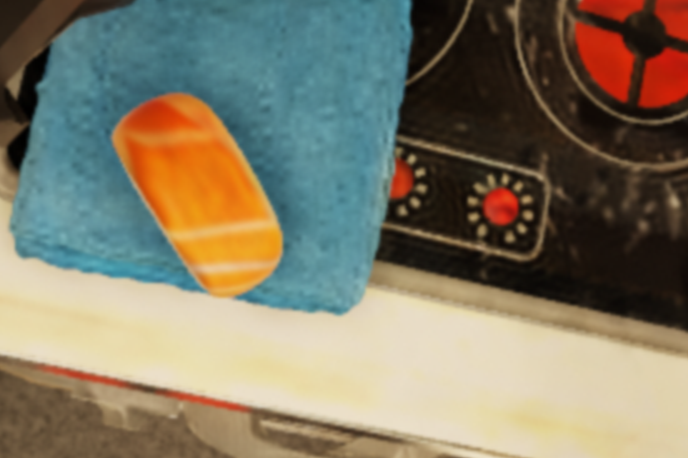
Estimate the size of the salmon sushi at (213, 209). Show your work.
Actual span ≈ 5.8 cm
Endpoints: (145, 102), (259, 282)
Span in pixels = √((259 - 145)² + (282 - 102)²) = 213 px
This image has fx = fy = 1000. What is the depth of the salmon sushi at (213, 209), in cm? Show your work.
Depth = focal length × actual span / span in pixels = 1000 × 5.8 / 213 = 27.2 cm
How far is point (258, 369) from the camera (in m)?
0.31
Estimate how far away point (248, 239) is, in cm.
27.5
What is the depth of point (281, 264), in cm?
30.0
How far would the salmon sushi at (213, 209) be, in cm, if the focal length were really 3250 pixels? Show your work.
Depth = focal length × actual span / span in pixels = 3250 × 5.8 / 213 = 88.5 cm
